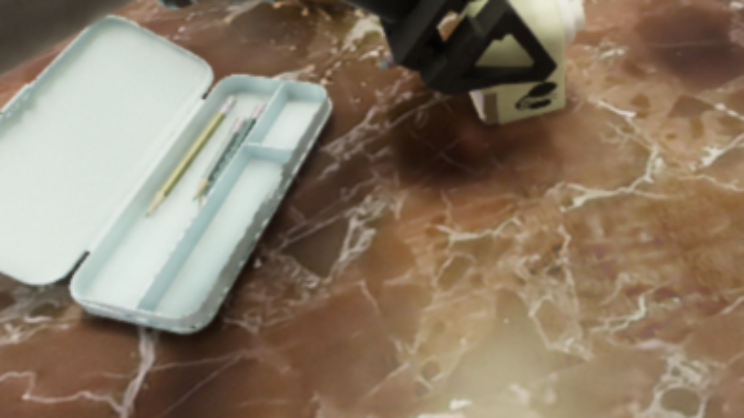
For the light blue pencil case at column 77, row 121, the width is 18.7 cm.
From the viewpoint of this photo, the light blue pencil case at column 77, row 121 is 51.7 cm away.
